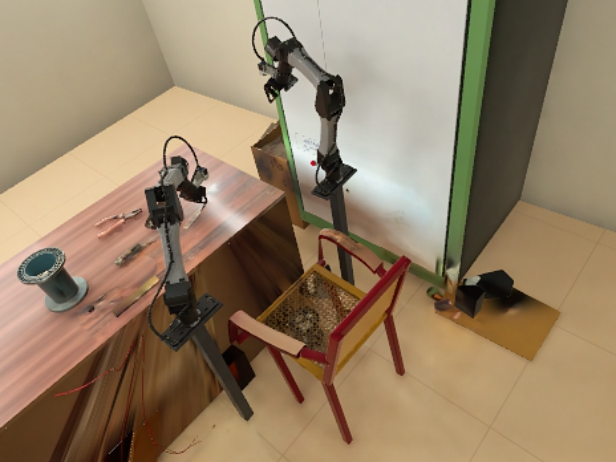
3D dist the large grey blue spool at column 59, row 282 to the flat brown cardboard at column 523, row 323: 2.0 m
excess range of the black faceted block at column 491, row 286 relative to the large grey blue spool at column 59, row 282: 0.6 m
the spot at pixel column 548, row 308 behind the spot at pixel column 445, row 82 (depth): 0.7 m
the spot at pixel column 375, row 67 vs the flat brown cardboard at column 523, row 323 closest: the spot at pixel column 375, row 67
